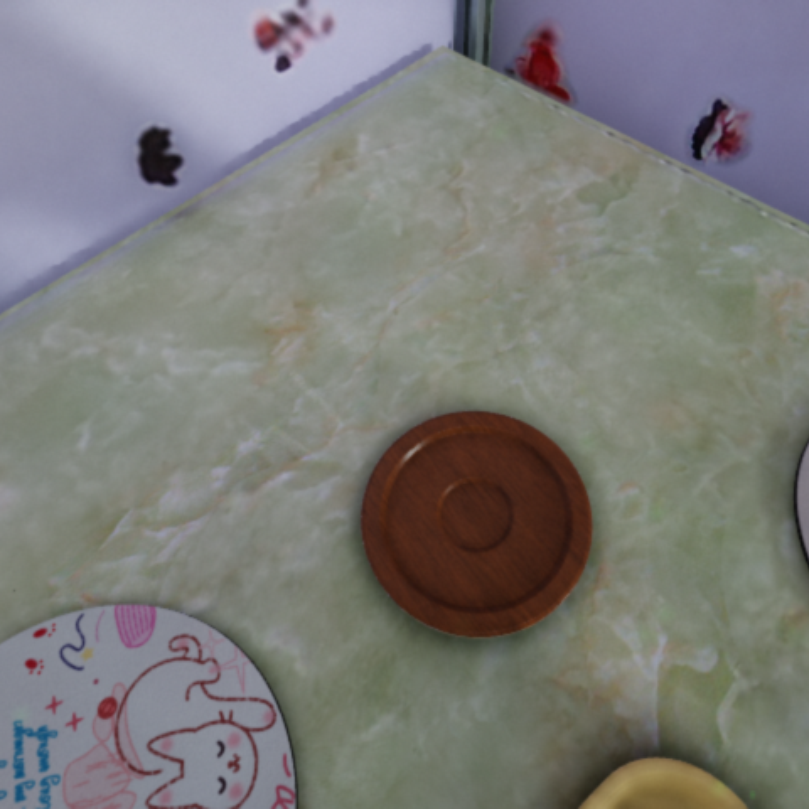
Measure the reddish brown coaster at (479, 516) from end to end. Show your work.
Actual span ≈ 10.8 cm
Edge pixels: (394, 442), (558, 606)
Apparent span = √((558 - 394)² + (606 - 442)²) = 232 px
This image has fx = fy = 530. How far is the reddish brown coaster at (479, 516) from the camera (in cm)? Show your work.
Distance = focal length · actual span / apparent span = 530 · 10.8 / 232 = 24.7 cm
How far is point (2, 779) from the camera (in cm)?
21.7
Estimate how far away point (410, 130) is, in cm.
41.5
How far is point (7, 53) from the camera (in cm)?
28.5
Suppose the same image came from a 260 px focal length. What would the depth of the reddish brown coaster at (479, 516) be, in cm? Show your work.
Distance = focal length · actual span / apparent span = 260 · 10.8 / 232 = 12.1 cm
